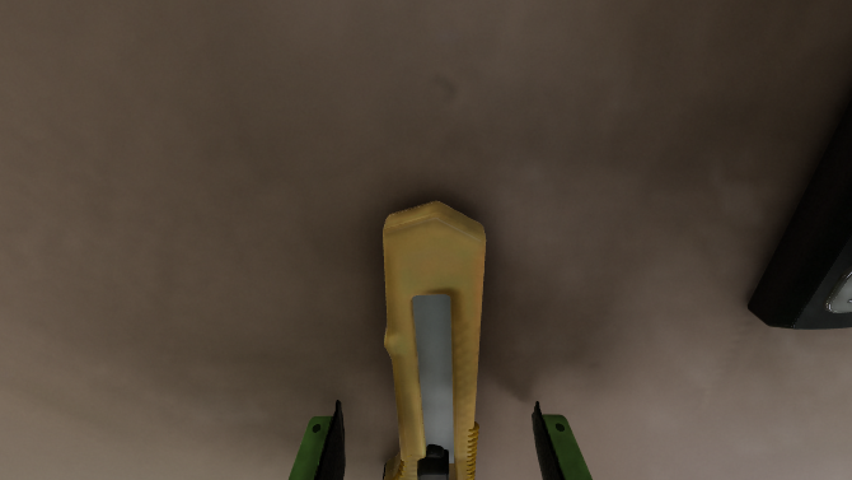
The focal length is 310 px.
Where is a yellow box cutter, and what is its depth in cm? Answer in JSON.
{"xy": [432, 315], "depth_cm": 7.7}
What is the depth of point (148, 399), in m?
0.110
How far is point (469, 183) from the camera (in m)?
0.070
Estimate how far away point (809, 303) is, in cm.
7.4
